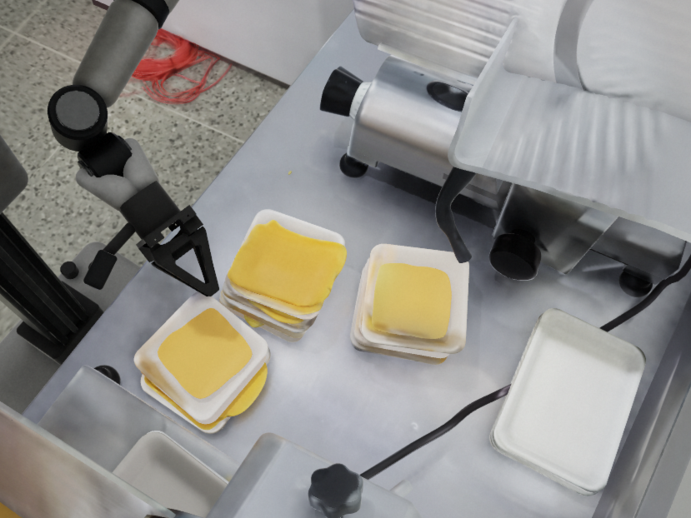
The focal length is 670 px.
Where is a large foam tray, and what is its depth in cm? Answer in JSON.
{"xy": [569, 390], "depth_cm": 85.1}
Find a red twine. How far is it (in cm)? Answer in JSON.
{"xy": [184, 50], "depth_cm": 219.8}
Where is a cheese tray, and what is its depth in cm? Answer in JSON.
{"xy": [435, 306], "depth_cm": 84.1}
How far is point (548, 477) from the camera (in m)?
0.82
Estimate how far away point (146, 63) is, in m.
2.17
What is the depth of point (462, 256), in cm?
85.4
